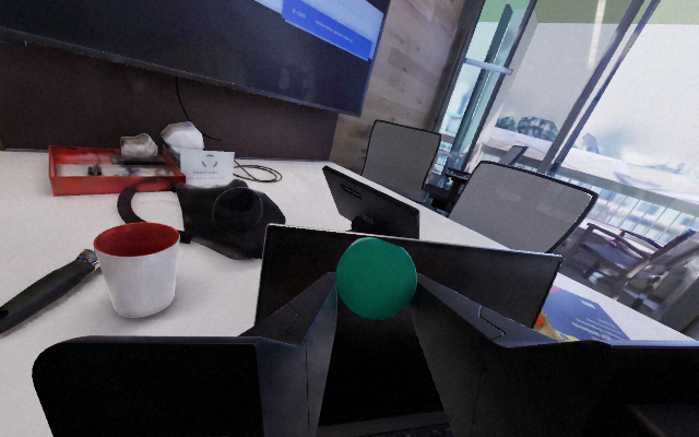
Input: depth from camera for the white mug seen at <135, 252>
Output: approximately 36.8 cm
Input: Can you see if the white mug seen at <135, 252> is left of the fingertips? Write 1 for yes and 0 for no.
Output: 1
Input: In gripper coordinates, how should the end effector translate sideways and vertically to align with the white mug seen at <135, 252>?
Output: left: 31.8 cm, then down: 8.8 cm
